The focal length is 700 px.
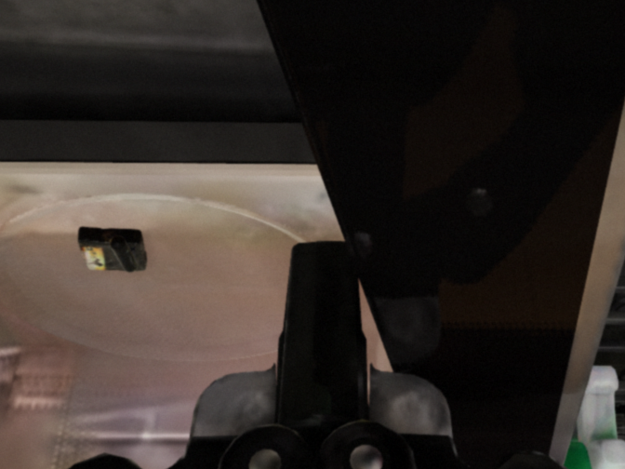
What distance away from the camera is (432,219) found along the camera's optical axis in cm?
6.8

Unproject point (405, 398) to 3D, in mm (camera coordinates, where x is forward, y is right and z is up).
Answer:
(98, 13, -23)

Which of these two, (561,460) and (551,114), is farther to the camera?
(561,460)

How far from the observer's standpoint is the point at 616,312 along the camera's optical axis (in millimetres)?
584

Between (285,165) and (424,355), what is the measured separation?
0.375 metres

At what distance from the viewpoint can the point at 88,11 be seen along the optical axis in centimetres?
44.0

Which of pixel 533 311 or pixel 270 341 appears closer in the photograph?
pixel 533 311

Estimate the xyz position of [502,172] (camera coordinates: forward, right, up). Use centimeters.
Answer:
(6.2, 1.7, 0.6)

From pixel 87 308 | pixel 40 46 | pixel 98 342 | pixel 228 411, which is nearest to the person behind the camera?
pixel 228 411

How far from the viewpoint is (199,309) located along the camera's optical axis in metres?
0.627

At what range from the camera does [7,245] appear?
0.532 metres

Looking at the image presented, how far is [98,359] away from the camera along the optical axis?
73.5 cm

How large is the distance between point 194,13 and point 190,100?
3.17 inches

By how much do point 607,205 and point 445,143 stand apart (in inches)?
0.76

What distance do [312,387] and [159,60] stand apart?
414 millimetres

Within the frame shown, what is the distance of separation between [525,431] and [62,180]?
41.8 centimetres

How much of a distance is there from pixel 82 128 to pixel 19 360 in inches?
13.74

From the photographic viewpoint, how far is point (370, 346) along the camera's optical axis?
730mm

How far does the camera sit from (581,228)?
0.229ft

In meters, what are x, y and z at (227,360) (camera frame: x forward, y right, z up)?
(0.734, -0.088, -0.131)

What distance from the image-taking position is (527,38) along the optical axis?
1.92 inches

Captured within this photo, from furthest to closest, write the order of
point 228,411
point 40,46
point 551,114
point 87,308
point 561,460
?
point 87,308, point 40,46, point 561,460, point 228,411, point 551,114

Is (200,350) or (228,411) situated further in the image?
(200,350)
